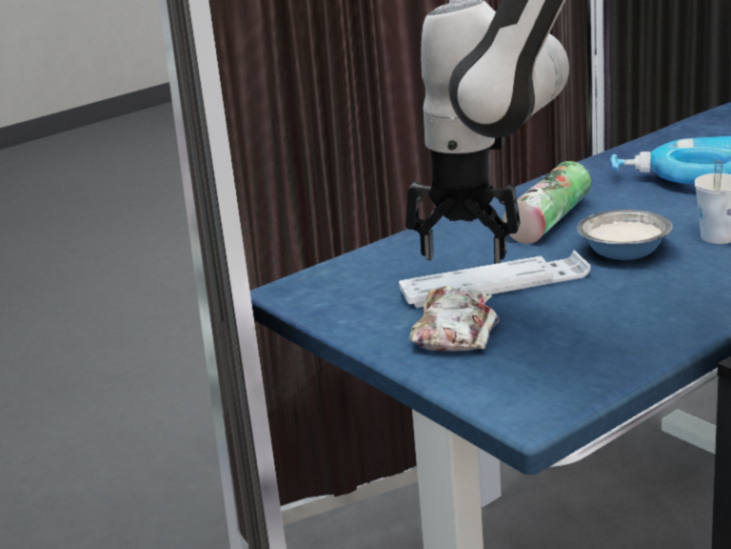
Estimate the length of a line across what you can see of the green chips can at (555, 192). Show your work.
Real size ≈ 6.6 cm
Edge pixels: (543, 177), (570, 209)
Size in pixels = √((570 − 543)² + (209 − 177)²) = 42 px
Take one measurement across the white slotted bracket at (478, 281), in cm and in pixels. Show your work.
Real size ≈ 27.3 cm
Edge pixels: (403, 295), (587, 262)
Size in pixels = √((587 − 403)² + (295 − 262)²) = 187 px
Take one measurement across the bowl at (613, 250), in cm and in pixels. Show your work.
Real size ≈ 11.8 cm
Edge pixels: (581, 234), (666, 234)
Size in pixels = 666 − 581 = 85 px
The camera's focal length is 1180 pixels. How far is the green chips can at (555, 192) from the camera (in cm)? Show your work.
Distance = focal length × real size / size in pixels = 1180 × 6.6 / 42 = 185.4 cm
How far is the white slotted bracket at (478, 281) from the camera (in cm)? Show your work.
Distance = focal length × real size / size in pixels = 1180 × 27.3 / 187 = 172.3 cm
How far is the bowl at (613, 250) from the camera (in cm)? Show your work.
Distance = focal length × real size / size in pixels = 1180 × 11.8 / 85 = 163.8 cm
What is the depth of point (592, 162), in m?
2.103
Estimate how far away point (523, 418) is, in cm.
134.5
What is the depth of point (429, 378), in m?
1.448
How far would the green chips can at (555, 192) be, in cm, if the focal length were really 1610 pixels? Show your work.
Distance = focal length × real size / size in pixels = 1610 × 6.6 / 42 = 253.0 cm
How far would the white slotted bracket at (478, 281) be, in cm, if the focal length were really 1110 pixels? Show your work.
Distance = focal length × real size / size in pixels = 1110 × 27.3 / 187 = 162.0 cm
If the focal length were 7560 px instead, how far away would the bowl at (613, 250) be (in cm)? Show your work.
Distance = focal length × real size / size in pixels = 7560 × 11.8 / 85 = 1049.5 cm
